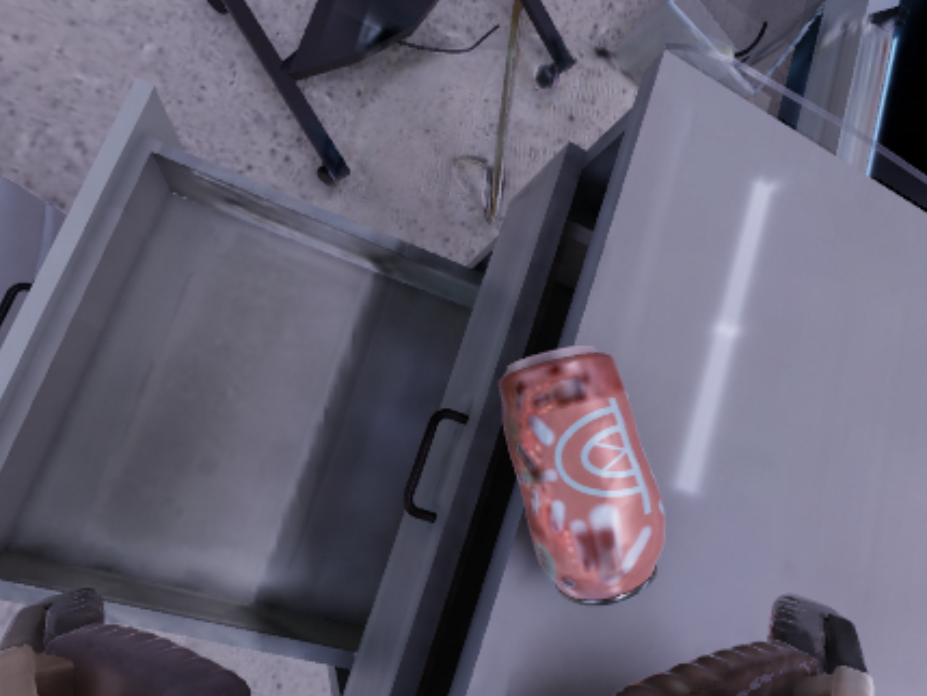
real length of the red soda can at <575, 498>: 12.3 centimetres
closer to viewer the rolling table at <338, 27> vs the red soda can at <575, 498>: the red soda can
the red soda can at <575, 498>_width: 6.4 centimetres
measured distance the rolling table at <338, 27> to the red soda can at <575, 498>: 117.5 centimetres
